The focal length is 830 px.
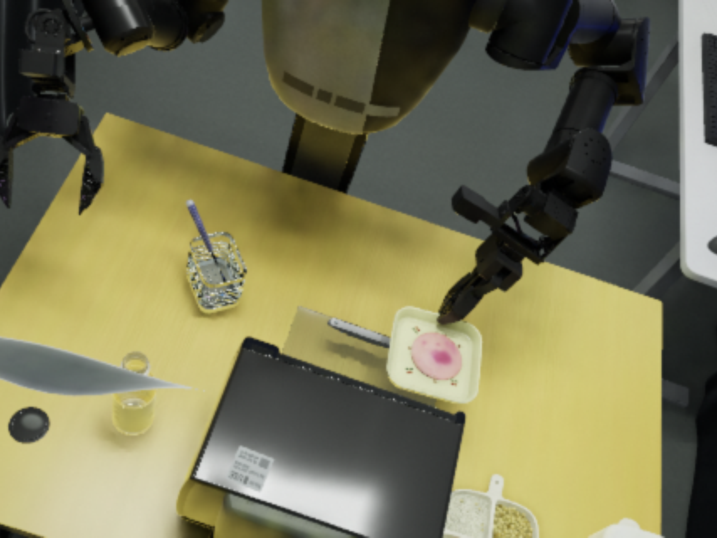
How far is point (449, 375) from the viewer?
53.13 inches

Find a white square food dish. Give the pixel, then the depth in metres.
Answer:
(412, 382), 1.329 metres

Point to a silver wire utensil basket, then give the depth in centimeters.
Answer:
(210, 303), 141.6 centimeters

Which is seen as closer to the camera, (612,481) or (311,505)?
(311,505)

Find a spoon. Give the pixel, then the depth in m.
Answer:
[197, 222], 1.390 m

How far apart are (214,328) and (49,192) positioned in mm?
1149

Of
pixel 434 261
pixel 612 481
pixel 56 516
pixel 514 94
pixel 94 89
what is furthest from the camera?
pixel 514 94

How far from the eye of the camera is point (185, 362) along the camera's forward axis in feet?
4.57

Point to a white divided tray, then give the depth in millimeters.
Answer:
(491,495), 1371 millimeters

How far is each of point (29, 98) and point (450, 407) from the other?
847mm

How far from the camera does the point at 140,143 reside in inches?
64.05

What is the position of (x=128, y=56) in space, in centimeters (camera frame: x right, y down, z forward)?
(-75.4, -69.6, 271.2)

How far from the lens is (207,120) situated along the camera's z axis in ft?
8.66

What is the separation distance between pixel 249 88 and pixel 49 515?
72.07 inches

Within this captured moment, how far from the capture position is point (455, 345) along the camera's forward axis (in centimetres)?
138.5

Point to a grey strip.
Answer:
[51, 377]

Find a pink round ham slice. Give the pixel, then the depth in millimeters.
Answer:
(435, 348), 1372 millimeters

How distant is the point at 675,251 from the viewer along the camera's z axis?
2.00 m

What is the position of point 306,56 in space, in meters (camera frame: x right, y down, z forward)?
(-0.075, -0.305, 1.189)

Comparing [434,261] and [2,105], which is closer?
[434,261]

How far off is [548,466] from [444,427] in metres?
0.33

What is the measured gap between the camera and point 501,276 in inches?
51.50

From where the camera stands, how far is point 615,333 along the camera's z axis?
64.85 inches
